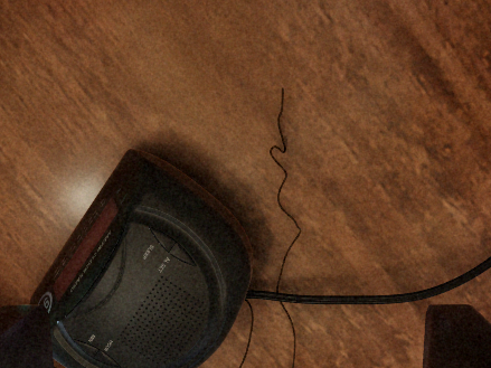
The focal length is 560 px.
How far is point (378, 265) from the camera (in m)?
0.348
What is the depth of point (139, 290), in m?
0.301
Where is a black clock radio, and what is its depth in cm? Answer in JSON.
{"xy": [166, 315], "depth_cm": 30.6}
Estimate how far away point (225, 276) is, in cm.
30.5
